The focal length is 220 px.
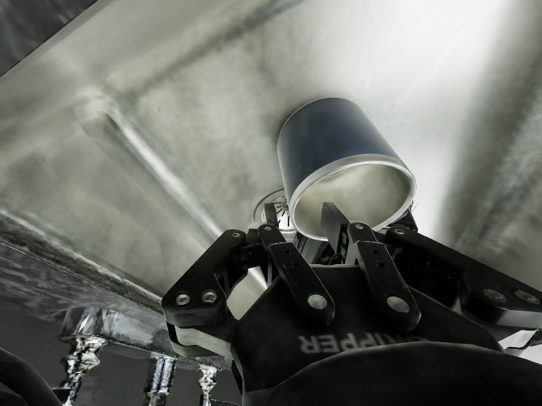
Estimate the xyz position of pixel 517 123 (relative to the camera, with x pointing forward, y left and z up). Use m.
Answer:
(0.258, -0.240, 0.078)

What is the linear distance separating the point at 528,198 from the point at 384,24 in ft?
0.954

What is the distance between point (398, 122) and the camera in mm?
242

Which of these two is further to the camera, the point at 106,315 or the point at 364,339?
the point at 106,315

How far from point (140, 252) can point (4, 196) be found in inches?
4.06

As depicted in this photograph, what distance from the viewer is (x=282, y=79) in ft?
0.650

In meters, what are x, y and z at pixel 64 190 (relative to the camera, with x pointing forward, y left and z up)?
(0.141, 0.152, 0.009)

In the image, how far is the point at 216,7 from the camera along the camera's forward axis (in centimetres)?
12.8

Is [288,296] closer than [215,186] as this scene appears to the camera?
Yes

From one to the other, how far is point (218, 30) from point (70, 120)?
0.127 meters

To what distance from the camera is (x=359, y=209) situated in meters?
0.220

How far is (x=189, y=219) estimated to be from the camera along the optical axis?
0.282 m

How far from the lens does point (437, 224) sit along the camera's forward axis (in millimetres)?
374

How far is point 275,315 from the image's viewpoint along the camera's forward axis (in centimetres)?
7.5

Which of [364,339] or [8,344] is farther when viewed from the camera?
[8,344]

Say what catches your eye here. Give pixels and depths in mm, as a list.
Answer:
- curved metal handle (218, 405): 301 mm
- blue mug (314, 162): 160 mm

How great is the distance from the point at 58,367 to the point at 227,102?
0.311 m

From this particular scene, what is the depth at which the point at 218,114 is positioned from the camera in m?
0.211
